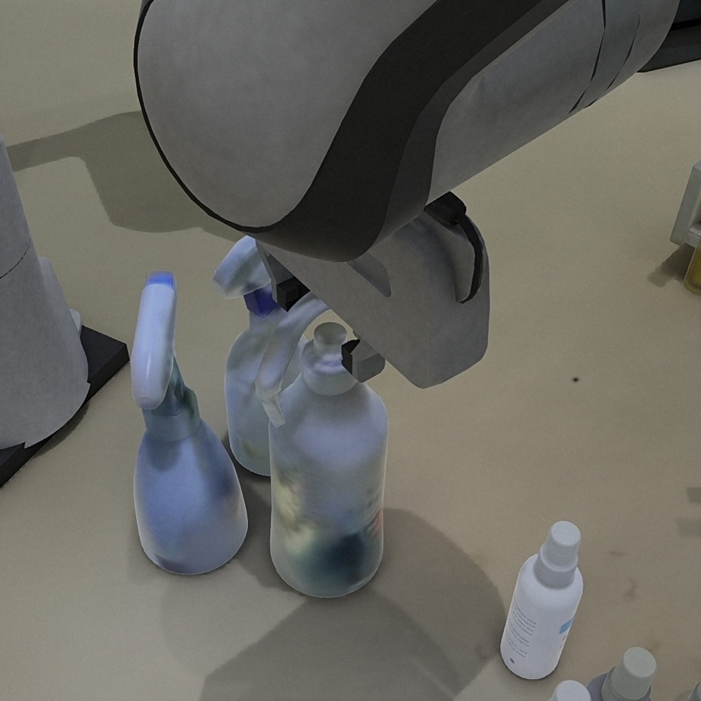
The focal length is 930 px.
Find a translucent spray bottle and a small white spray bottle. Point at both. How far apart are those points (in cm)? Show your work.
Translucent spray bottle: at (334, 437), depth ≈ 52.3 cm
Small white spray bottle: at (532, 639), depth ≈ 54.8 cm
Difference across the image ≈ 16.8 cm
Depth difference = 54.8 − 52.3 = 2.5 cm
Total distance = √(difference across the image² + depth difference²) = √(16.8² + 2.5²) = 17.0 cm
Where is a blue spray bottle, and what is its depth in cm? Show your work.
Location: (187, 539)
Edge pixels: (135, 509), (240, 486)
Apparent span = √((240 − 135)² + (509 − 486)²) = 107 px
Actual span ≈ 7.0 cm
Distance from the camera = focal length × actual span / apparent span = 930 × 7.0 / 107 = 60.8 cm
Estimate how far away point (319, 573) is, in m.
0.599
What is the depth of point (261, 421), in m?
0.647
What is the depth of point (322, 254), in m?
0.259
